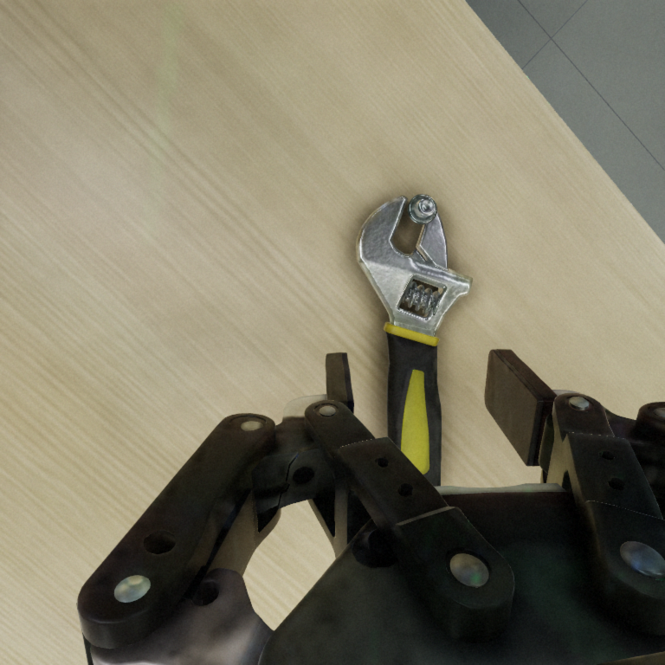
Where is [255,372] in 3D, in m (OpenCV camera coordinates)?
(-0.039, 0.020, 0.249)

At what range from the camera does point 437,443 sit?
0.243 metres

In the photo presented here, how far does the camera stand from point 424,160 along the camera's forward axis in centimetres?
23.5

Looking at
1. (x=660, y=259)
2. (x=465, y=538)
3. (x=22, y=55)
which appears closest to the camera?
(x=465, y=538)

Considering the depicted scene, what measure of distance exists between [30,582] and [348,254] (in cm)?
24.3

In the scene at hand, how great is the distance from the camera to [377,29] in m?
0.225

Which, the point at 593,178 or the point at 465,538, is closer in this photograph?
the point at 465,538

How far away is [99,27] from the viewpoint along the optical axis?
22.0 centimetres

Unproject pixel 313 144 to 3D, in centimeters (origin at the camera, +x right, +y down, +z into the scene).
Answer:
(-0.9, -8.9, 23.2)

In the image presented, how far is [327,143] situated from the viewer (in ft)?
0.762

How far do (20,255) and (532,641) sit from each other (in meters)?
0.257

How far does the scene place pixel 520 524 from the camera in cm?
8.7

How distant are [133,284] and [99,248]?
0.023 metres

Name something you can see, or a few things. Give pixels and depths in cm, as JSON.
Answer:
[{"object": "shifting spanner", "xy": [403, 331], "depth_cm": 23.3}]

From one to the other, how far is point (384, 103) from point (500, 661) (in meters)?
0.224

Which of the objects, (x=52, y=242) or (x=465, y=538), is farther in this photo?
(x=52, y=242)

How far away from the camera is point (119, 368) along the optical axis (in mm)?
247

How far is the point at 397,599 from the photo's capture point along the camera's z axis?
7.2cm
